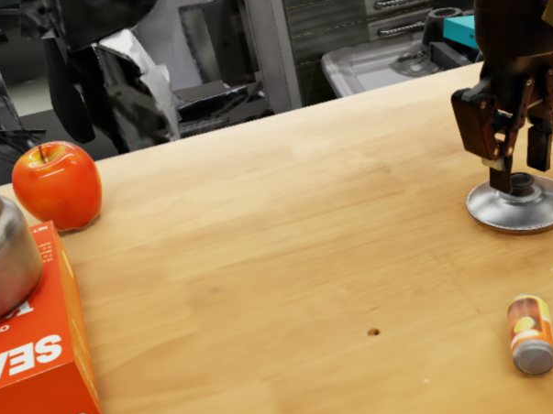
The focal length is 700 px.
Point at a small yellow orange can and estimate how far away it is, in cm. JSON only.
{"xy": [530, 349], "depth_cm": 44.8}
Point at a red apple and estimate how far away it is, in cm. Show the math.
Location: (54, 179)
Edge pixels: (26, 152), (93, 218)
Size in pixels = sqrt((93 - 26)^2 + (218 - 152)^2) = 94 px
True size: about 8.8 cm
Depth = focal length * true size / size in pixels = 700 * 8.8 / 94 = 65.5 cm
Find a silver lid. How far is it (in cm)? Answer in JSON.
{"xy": [485, 206], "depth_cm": 61.7}
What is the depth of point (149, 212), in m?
0.714
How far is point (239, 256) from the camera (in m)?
0.625
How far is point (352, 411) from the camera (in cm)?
45.6
